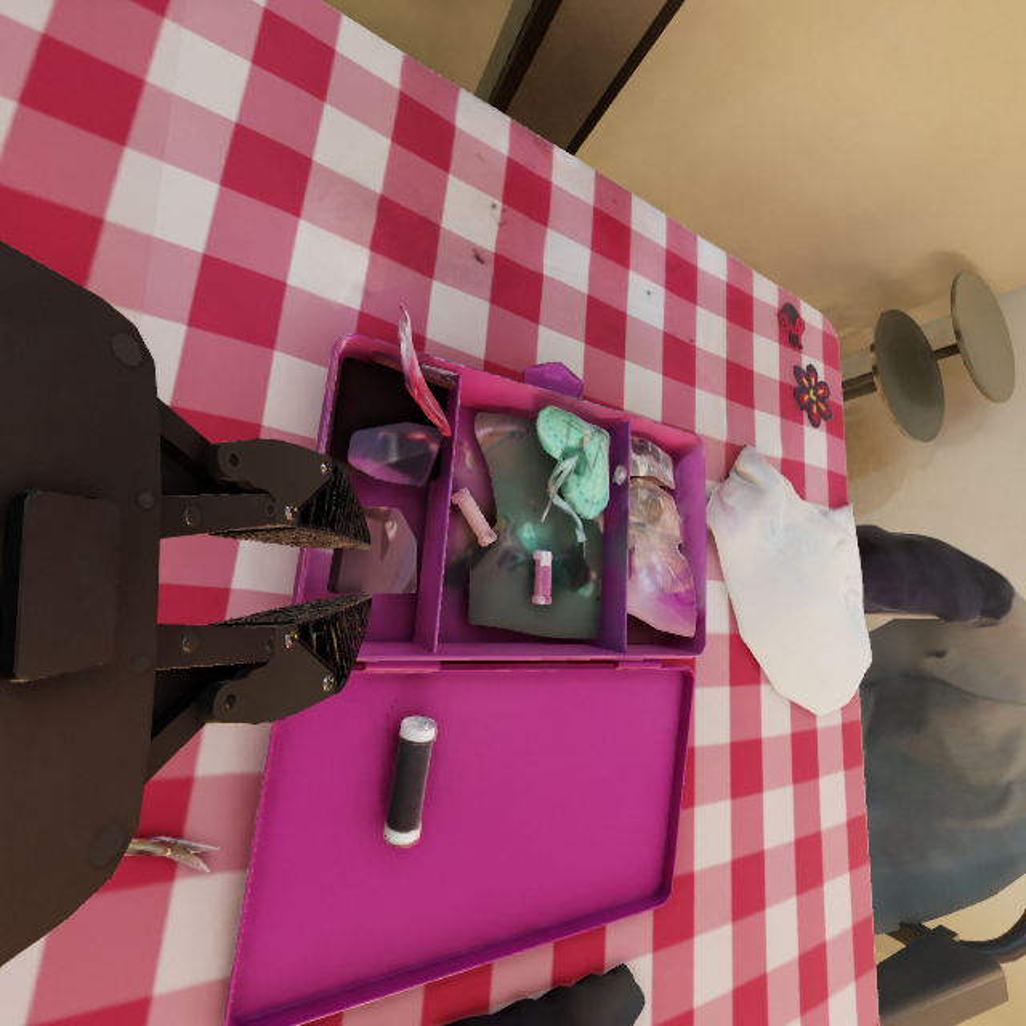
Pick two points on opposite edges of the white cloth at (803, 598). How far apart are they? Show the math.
Real size ~ 27.3 cm
Endpoints: (761, 453), (836, 708)
Size in pixels = sqrt((836 - 761)**2 + (708 - 453)**2) = 266 px
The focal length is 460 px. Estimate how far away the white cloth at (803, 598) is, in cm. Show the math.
Depth = focal length * real size / size in pixels = 460 * 27.3 / 266 = 47.2 cm
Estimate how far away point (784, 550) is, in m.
0.438
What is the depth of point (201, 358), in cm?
25.4
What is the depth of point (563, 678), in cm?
30.7
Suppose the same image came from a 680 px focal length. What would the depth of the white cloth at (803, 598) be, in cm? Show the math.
Depth = focal length * real size / size in pixels = 680 * 27.3 / 266 = 69.8 cm
